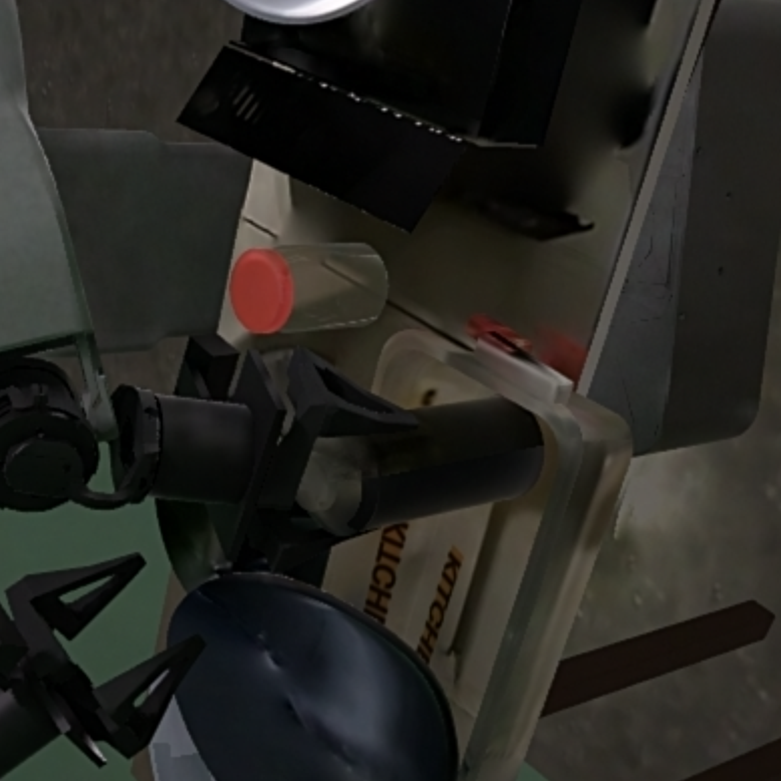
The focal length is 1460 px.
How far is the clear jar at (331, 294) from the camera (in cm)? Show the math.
Physical size: about 5.8 cm
Opposite edges: (329, 243), (333, 329)
Apparent size = sqrt((333 - 329)^2 + (329 - 243)^2) = 86 px
Depth = focal length * physical size / apparent size = 1460 * 5.8 / 86 = 98.5 cm
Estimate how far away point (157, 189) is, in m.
1.238
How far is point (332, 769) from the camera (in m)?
1.035
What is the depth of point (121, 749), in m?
0.905
